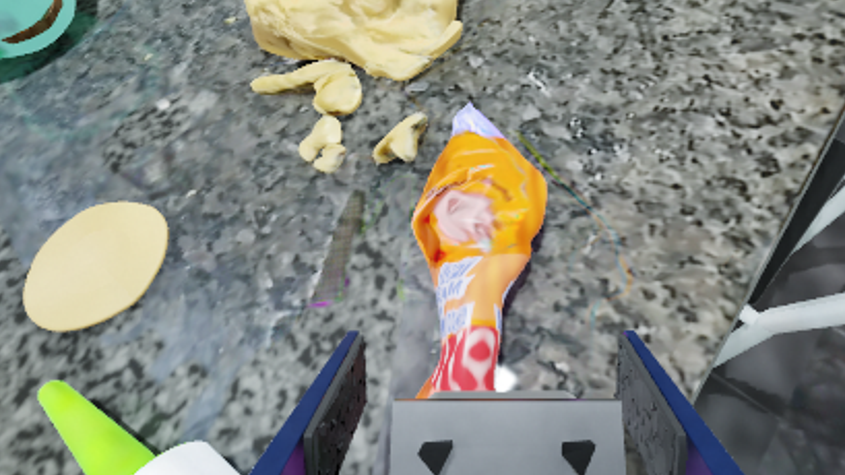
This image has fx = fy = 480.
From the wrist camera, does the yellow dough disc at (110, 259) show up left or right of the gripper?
From what I can see, left.
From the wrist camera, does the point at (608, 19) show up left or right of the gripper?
From what I can see, right.
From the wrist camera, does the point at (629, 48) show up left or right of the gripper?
From what I can see, right.
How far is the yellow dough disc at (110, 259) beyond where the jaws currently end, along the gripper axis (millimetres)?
Approx. 98 mm.
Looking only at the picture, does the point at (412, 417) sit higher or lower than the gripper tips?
The point at (412, 417) is lower in the picture.
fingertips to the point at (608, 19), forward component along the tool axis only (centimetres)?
Still 20.1 cm.
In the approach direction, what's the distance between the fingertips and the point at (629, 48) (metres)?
Looks like 0.181 m.
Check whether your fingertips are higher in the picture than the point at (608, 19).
No.
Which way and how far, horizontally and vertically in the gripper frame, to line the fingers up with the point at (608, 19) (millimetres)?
You'd move 86 mm to the right and 149 mm up.
